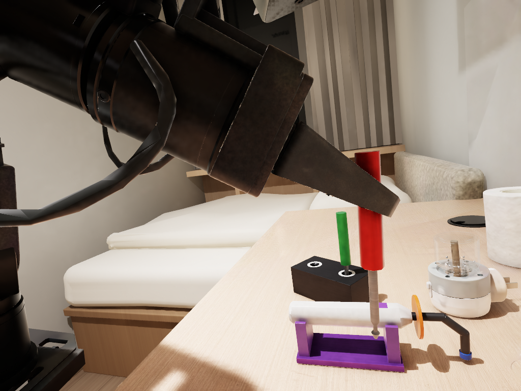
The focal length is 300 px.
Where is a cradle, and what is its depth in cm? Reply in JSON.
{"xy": [334, 345], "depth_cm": 28.6}
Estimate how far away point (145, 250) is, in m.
1.519
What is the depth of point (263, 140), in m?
0.102
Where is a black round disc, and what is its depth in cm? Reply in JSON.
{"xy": [466, 218], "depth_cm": 62.2}
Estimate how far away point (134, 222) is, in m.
1.928
